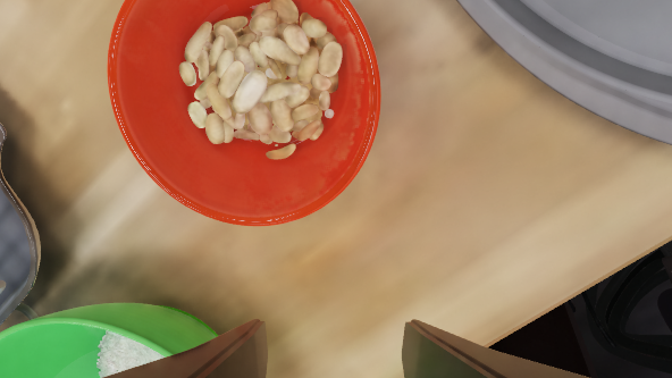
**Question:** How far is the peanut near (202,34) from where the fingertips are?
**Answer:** 16.2cm

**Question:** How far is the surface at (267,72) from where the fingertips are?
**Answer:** 15.0cm

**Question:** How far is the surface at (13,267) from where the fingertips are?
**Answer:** 24.7cm

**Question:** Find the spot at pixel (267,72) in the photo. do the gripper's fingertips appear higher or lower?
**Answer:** lower

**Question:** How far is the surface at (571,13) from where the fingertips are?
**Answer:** 17.4cm

